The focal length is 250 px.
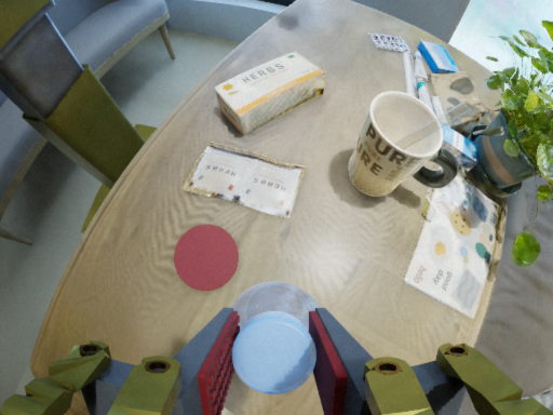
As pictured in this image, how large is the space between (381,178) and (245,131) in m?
0.209

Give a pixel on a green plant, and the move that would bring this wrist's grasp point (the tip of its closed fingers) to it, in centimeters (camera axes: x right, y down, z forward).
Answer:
(514, 151), offset (34.6, -13.7, 14.4)

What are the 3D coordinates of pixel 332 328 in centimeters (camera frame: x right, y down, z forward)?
(2.0, 4.3, 8.2)

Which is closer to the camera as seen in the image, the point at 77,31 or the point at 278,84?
the point at 278,84

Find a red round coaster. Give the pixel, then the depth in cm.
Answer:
[194,254], 32.0 cm

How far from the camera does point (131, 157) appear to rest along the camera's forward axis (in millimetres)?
565

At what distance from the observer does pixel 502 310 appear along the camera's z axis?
478 millimetres

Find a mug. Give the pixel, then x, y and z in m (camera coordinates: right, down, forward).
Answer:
[375, 143], at (0.104, -0.067, 0.248)

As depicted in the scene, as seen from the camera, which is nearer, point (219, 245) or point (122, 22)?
point (219, 245)

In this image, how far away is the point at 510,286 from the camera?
19.65 inches

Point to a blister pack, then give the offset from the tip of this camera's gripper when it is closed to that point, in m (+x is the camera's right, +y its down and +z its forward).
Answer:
[388, 42], offset (0.261, -0.440, 0.364)

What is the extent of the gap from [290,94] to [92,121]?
1.299 feet

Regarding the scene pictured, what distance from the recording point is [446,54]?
44.0 centimetres

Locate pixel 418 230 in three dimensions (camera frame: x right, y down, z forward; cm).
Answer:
(20.6, 3.4, 33.0)

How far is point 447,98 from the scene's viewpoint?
1.340 ft

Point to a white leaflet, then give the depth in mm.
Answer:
(449,244), 322 mm

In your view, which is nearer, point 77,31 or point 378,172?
point 378,172

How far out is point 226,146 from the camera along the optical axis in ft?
1.226

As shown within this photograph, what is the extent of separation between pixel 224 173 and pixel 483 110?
1.646 ft

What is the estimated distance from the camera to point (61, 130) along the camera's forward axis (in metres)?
0.333

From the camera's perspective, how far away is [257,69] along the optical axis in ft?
1.201

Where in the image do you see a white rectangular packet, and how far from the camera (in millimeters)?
(246, 183), 349 millimeters

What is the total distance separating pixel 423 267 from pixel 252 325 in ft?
1.045
